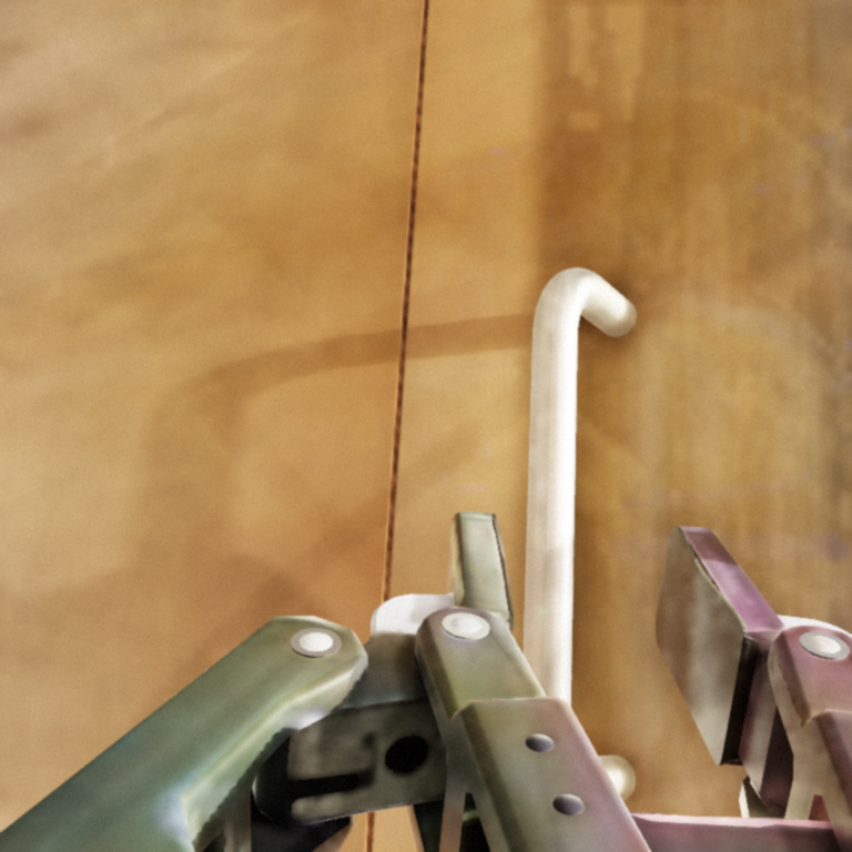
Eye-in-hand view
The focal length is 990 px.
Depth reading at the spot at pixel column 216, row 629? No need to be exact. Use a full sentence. The camera is separated from the spot at pixel column 216, row 629 by 27cm.
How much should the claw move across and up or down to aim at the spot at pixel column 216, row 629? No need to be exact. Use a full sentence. To aim the arm at the spot at pixel column 216, row 629, jog it 8cm left and 6cm down.
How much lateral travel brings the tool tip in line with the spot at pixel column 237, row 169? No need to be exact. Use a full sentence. Centering the tool tip on the spot at pixel column 237, row 169 calls for a sideways translation of 8cm left.
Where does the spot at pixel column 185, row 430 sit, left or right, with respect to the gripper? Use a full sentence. With the gripper as reference, the spot at pixel column 185, row 430 sits to the left.
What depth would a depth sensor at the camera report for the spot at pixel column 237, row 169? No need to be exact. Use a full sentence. The distance between the lens and the spot at pixel column 237, row 169 is 31cm.
